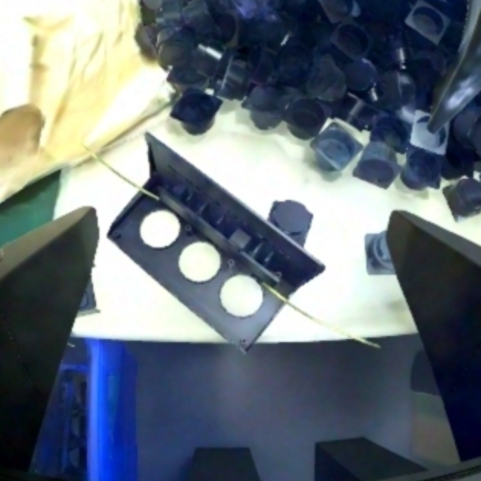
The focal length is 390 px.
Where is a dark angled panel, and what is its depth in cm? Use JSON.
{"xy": [234, 238], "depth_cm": 33.5}
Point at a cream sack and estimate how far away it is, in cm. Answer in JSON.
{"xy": [71, 32], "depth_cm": 29.9}
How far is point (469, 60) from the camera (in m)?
0.132
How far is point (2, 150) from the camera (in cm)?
40.8
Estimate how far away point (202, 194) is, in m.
0.340
